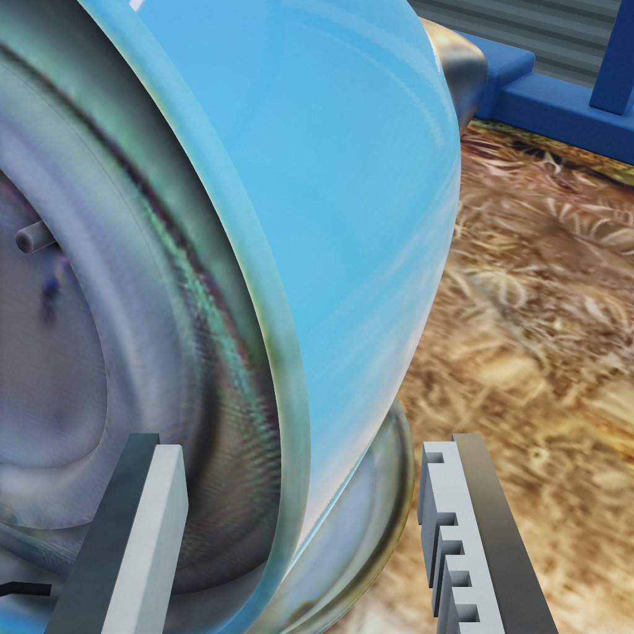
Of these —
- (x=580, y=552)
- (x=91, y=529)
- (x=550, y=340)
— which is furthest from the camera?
(x=550, y=340)

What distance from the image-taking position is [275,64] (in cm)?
9.9

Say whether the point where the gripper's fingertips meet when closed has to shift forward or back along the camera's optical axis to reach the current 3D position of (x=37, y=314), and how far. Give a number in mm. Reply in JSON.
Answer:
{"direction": "forward", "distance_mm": 34}

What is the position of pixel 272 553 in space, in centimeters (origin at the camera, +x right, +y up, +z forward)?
(-0.6, -3.4, 10.7)

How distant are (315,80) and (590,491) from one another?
17.7 cm

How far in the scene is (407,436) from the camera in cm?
22.0

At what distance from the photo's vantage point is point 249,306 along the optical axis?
0.367 ft

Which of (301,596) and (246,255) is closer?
(246,255)

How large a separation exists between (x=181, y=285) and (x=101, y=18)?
0.044 m

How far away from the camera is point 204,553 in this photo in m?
0.147

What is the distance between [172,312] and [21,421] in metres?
0.050

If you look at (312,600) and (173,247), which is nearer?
(173,247)

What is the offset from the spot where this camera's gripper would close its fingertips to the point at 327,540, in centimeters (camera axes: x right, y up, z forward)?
(0.4, -4.2, 11.2)

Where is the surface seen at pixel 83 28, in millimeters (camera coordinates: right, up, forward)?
(-32, 40, 103)

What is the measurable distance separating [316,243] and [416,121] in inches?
2.13

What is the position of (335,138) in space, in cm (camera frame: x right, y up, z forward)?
(0.3, 2.6, 10.6)

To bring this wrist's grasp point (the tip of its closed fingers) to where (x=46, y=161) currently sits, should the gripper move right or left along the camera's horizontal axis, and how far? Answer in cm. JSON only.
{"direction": "left", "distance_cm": 3.7}

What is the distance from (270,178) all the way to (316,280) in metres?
0.015

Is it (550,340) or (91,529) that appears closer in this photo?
(91,529)

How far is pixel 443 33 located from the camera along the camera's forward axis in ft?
0.693

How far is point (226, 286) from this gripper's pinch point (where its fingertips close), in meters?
0.032

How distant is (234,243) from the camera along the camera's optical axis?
3.36 inches

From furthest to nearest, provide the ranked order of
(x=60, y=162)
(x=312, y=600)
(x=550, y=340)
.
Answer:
(x=550, y=340)
(x=312, y=600)
(x=60, y=162)

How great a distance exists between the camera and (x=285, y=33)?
10.4 cm

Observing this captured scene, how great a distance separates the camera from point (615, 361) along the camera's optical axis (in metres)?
0.287

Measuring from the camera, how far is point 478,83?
21.0 cm

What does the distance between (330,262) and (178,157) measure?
2.7 cm
